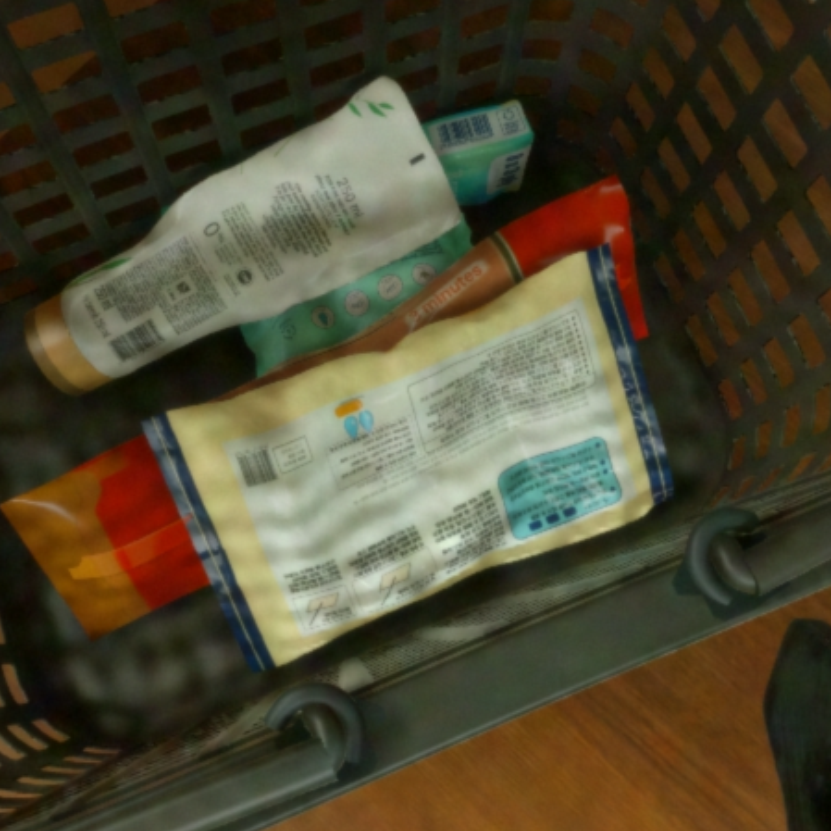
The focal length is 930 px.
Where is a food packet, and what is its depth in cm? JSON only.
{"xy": [69, 524], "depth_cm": 38.1}
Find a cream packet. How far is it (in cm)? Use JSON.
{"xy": [298, 506], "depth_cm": 39.1}
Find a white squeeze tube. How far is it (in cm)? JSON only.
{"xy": [345, 165], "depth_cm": 40.8}
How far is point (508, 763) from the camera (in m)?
0.46
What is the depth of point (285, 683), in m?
0.43
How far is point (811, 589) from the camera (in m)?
0.20
